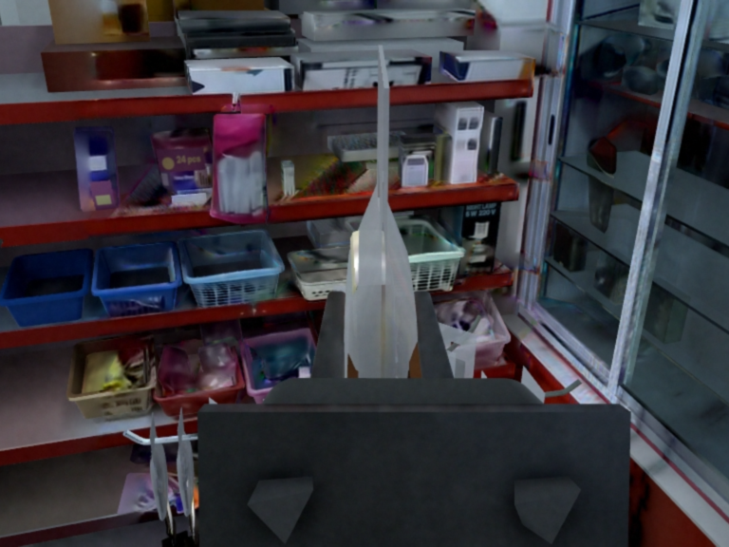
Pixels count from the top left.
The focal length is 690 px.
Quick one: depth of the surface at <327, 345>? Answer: 129 millimeters
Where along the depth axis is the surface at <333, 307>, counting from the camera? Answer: 142 millimeters
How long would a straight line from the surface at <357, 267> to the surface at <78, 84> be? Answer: 1952 millimeters
